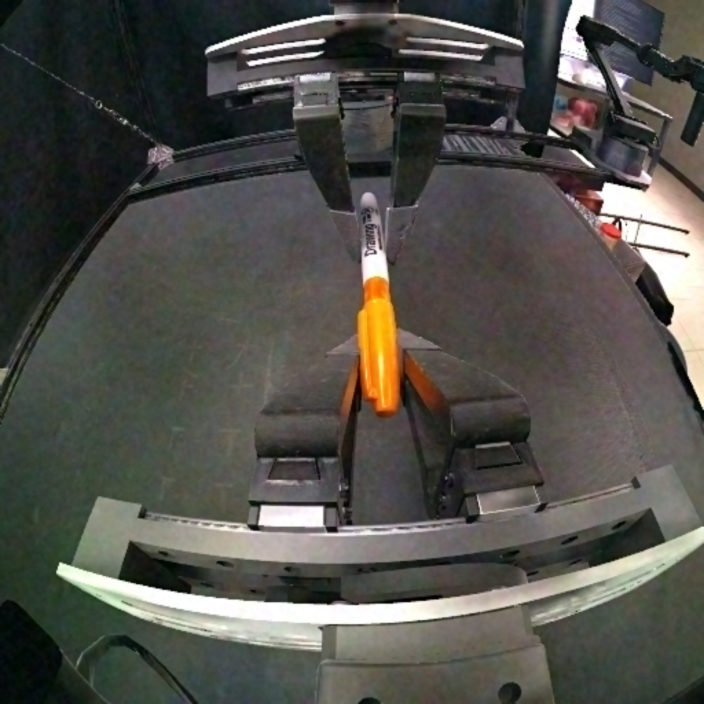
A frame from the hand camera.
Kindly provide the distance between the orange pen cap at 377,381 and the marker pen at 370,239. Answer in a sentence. I'd say 8.2 centimeters.
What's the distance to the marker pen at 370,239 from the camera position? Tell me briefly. Around 16.9 centimeters.
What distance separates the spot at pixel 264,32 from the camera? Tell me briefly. Roughly 10.3 centimeters.
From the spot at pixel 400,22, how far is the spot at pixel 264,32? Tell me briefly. Around 5.8 centimeters, point to point.
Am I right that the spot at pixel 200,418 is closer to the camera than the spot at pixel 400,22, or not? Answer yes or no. No.
